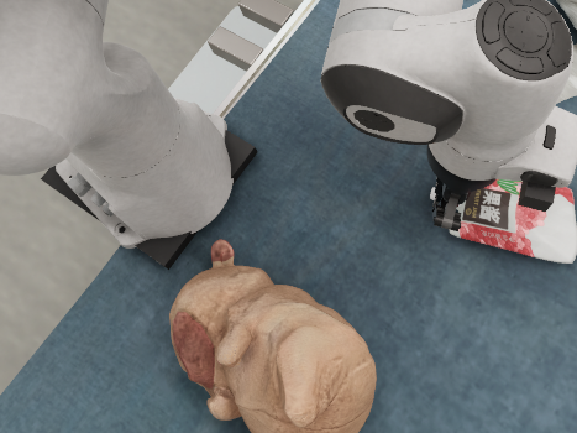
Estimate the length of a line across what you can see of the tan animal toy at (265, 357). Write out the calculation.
Real span ≈ 21.7 cm
Edges: (175, 300), (364, 421)
Span in pixels = √((364 - 175)² + (421 - 300)²) = 224 px
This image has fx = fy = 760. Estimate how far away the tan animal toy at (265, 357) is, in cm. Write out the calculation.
Distance = focal length × real span / span in pixels = 760 × 21.7 / 224 = 73.6 cm
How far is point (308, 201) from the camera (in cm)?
86.3
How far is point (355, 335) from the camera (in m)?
0.687
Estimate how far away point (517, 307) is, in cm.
78.0
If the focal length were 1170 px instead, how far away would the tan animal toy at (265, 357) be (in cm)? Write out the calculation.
Distance = focal length × real span / span in pixels = 1170 × 21.7 / 224 = 113.3 cm
